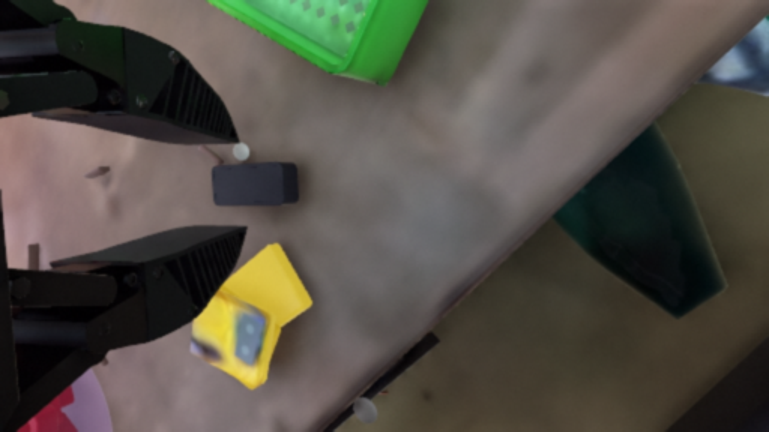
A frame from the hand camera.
**What is the lateral distance, with direction, from the gripper tips to the spot at [284, 312]?**
Laterally, the spot at [284, 312] lies away from the gripper tips by 25 millimeters to the right.

**Can you see if the spot at [292, 293] is left of the fingertips? Reply YES or NO.**
NO

**Is the spot at [259, 297] less than 100 millimeters from where the fingers end? Reply YES or NO.**
YES

**The spot at [292, 293] relative to the end effector axis, up/down, as seen from the wrist camera?**
In the tool frame, the up-or-down offset from the tool line to the spot at [292, 293] is 46 millimeters down.

**how much further does the gripper need to advance to be level with the spot at [284, 312]**
The forward offset of the spot at [284, 312] from the gripper's fingertips along the tool axis is 10 millimeters.

